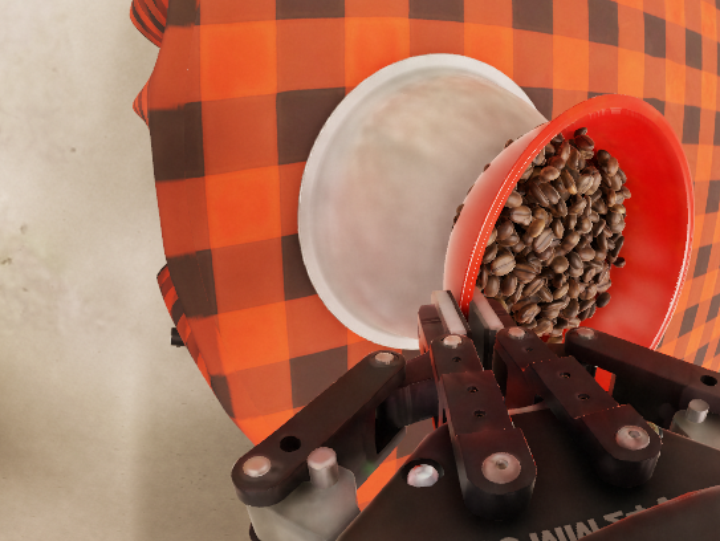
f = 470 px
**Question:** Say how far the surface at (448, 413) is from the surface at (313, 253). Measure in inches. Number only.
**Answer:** 7.5

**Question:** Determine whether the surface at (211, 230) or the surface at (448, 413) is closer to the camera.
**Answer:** surface at (448, 413)

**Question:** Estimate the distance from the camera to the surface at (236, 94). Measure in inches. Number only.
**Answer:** 9.0

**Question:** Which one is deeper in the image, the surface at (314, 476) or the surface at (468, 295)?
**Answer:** surface at (468, 295)

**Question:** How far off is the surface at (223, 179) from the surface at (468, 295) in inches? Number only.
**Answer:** 6.0

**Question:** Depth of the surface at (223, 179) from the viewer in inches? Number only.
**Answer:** 9.5

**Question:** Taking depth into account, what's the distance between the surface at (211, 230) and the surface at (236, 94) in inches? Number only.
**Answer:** 3.0

